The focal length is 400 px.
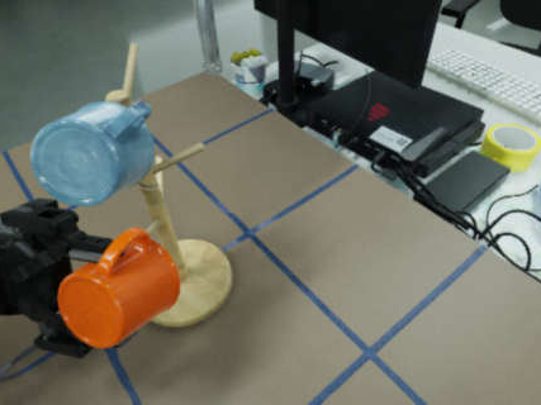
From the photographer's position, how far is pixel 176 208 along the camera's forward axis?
0.655 meters

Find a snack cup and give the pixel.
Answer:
[256, 68]

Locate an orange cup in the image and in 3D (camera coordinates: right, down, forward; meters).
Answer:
[95, 311], at (-0.133, 0.083, 0.304)

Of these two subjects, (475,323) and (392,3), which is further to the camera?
(392,3)

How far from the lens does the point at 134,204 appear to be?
66.5 centimetres

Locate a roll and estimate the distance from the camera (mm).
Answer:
(496, 149), 782 mm

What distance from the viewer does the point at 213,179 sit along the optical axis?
70.0cm

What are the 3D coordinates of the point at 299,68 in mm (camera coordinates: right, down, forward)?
(72, -332, 993)

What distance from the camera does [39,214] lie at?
0.328 metres

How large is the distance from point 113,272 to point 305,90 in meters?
0.823

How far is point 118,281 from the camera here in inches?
11.84

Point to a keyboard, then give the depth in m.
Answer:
(537, 100), 0.925 m

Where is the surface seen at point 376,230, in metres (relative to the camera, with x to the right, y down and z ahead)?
(0.160, 0.043, 0.603)

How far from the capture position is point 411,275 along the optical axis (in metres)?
0.546

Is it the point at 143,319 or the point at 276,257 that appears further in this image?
the point at 276,257

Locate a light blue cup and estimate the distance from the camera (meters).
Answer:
(77, 151), 0.283 meters

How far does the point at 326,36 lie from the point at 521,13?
4.105 ft

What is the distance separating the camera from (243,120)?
2.685 feet

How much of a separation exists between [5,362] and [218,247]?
0.973 ft

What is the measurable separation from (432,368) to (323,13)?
0.713 m

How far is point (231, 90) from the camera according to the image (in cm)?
90.3

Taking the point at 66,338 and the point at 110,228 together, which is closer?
the point at 66,338
